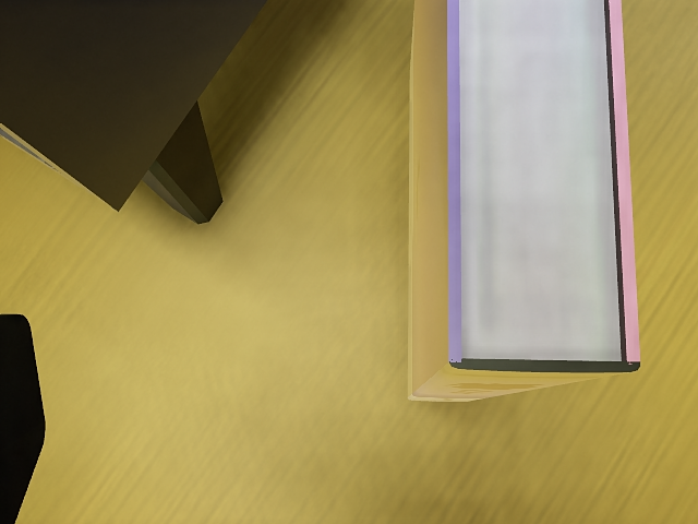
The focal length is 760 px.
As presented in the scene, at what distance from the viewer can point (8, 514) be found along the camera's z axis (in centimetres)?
7.1

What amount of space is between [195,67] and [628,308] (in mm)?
171

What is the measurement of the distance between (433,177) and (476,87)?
0.121ft

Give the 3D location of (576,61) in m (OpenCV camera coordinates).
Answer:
(0.038, -0.034, 0.128)

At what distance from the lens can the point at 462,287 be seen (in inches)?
4.77

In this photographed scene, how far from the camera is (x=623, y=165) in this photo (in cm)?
12.2

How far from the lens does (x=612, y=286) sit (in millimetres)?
120

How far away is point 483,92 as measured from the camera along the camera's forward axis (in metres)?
0.128

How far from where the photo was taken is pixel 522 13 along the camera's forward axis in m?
0.130

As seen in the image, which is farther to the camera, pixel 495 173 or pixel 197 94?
pixel 197 94

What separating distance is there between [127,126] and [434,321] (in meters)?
0.122

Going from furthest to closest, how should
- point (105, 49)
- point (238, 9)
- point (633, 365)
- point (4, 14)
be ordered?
1. point (238, 9)
2. point (105, 49)
3. point (4, 14)
4. point (633, 365)

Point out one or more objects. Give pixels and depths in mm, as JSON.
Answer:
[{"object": "book", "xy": [525, 122], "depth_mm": 126}]

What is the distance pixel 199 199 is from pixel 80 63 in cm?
16.6

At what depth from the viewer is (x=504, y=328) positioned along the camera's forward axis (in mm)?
120

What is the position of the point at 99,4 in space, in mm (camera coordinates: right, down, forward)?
(-60, -62, 183)

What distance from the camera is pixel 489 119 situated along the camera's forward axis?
12.7 cm
